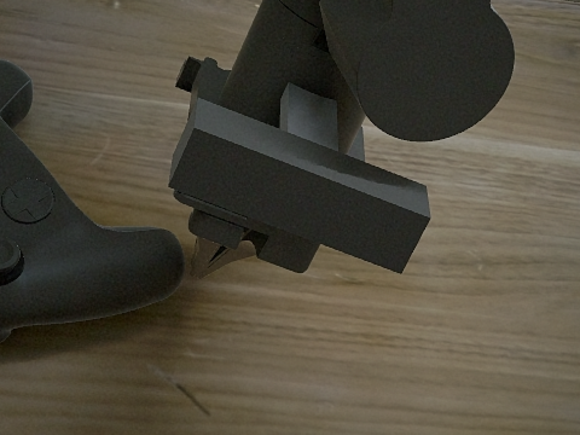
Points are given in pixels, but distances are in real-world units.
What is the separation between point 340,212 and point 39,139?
0.902 feet

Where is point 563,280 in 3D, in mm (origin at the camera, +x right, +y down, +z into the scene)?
(130, 30, 825)

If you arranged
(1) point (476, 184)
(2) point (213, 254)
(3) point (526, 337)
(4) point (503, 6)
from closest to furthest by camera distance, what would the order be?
(2) point (213, 254) → (3) point (526, 337) → (1) point (476, 184) → (4) point (503, 6)

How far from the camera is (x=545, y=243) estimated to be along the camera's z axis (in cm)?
83.8

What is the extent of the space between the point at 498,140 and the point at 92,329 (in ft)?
0.76

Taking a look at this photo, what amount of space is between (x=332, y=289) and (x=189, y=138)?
22.5 cm

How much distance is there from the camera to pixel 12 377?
30.05 inches

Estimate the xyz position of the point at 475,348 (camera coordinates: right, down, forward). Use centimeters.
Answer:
(8.5, 6.0, 79.7)

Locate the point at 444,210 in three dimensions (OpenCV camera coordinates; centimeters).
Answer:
(7.5, -0.3, 84.4)

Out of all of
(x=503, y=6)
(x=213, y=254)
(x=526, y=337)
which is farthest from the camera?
(x=503, y=6)

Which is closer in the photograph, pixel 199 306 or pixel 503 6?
pixel 199 306

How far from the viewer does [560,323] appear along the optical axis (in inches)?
31.90

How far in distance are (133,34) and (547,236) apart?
23.6cm

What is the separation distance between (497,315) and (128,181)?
18.7 cm

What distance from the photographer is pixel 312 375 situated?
2.557 ft

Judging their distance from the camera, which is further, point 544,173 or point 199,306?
point 544,173

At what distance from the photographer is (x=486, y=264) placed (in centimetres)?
82.7

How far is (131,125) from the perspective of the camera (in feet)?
2.81

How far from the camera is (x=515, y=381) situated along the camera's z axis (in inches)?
31.03

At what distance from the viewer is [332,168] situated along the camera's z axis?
615mm

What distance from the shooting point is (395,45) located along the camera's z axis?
58.5 centimetres

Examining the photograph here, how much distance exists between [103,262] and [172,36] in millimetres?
181

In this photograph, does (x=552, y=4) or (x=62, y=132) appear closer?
(x=62, y=132)
